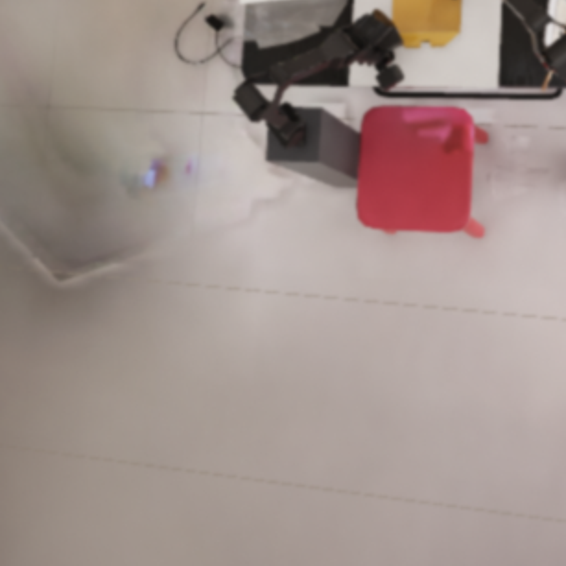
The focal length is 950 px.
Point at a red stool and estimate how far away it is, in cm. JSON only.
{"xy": [437, 165], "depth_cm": 261.3}
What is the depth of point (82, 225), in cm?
330.7
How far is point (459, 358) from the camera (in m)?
2.966
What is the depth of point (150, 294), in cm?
322.2
